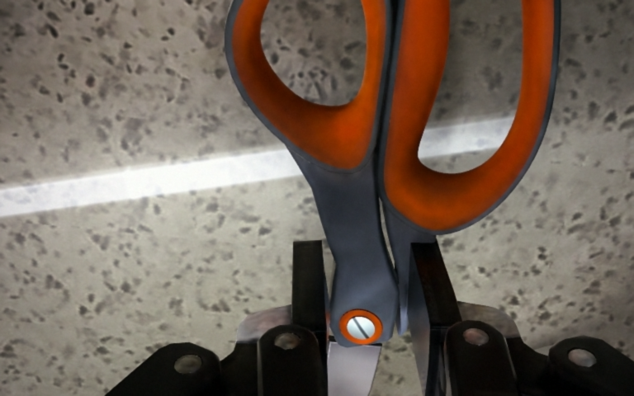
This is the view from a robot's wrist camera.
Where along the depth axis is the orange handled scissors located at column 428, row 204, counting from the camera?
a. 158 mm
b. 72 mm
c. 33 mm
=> a
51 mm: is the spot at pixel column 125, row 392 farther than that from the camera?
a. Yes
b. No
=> a
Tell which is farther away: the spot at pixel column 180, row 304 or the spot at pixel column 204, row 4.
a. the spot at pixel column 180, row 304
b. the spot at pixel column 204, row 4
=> a
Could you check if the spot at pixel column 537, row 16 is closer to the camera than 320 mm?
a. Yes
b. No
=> a
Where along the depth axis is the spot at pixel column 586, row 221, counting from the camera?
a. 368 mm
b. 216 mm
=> b
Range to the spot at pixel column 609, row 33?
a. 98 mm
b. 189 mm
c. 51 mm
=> b
